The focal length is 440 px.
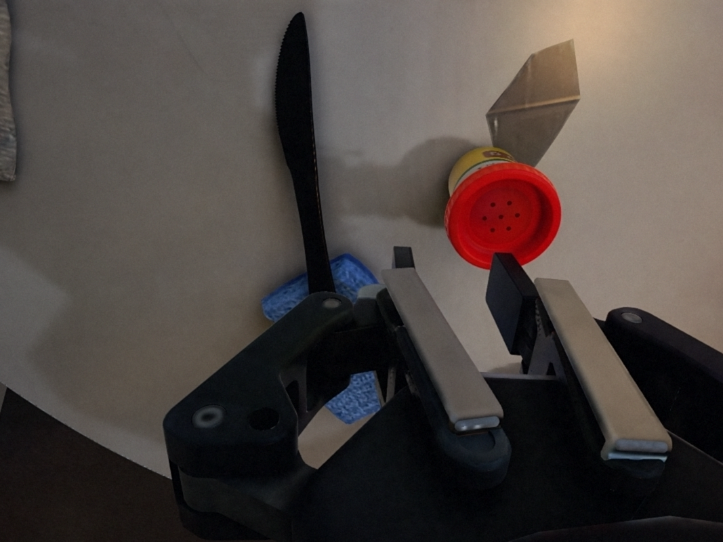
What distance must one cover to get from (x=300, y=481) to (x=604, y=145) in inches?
9.20

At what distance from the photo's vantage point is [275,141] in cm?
24.0

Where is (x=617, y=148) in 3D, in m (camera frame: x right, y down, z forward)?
(0.137, -0.066, 0.233)

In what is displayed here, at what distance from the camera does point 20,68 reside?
228 mm

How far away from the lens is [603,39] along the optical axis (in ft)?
0.682

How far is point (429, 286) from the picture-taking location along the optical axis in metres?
0.284

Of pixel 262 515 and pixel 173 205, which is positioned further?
pixel 173 205

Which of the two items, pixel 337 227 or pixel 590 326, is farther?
pixel 337 227

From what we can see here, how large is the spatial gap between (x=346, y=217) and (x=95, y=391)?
0.247 m

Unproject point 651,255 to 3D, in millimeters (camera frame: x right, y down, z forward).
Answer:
(177, -10, 265)

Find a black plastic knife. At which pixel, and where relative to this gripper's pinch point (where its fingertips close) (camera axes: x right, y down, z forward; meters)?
(301, 120), offset (-0.064, -0.077, 0.053)

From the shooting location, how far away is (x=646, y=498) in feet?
0.232

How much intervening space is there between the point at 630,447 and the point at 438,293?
21.8cm

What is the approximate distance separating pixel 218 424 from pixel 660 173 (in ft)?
0.858

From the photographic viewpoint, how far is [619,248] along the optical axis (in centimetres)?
26.4

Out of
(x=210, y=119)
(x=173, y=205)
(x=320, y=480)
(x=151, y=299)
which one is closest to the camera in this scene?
(x=320, y=480)

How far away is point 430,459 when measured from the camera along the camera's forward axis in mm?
77

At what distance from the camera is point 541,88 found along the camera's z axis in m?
0.220
